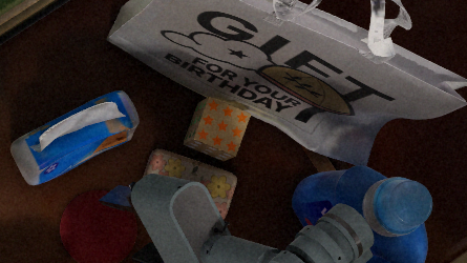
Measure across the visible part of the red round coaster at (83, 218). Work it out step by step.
Physical size ≈ 9.3 cm
Opposite edges: (67, 204), (126, 256)
Apparent size = sqrt((126 - 67)^2 + (256 - 204)^2) = 79 px
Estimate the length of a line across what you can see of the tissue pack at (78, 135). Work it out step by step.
Physical size ≈ 14.8 cm
Opposite edges: (17, 166), (135, 108)
Apparent size = sqrt((135 - 17)^2 + (166 - 108)^2) = 131 px
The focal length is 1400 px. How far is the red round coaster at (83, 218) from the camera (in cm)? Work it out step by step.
Distance = focal length * physical size / apparent size = 1400 * 9.3 / 79 = 164.8 cm
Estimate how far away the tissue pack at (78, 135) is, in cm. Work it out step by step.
Distance = focal length * physical size / apparent size = 1400 * 14.8 / 131 = 158.2 cm
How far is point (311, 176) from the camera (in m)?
1.666
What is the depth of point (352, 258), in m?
1.303
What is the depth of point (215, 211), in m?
1.403
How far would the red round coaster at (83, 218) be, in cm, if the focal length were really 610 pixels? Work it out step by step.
Distance = focal length * physical size / apparent size = 610 * 9.3 / 79 = 71.8 cm
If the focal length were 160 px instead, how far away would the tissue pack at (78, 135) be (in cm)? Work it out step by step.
Distance = focal length * physical size / apparent size = 160 * 14.8 / 131 = 18.1 cm
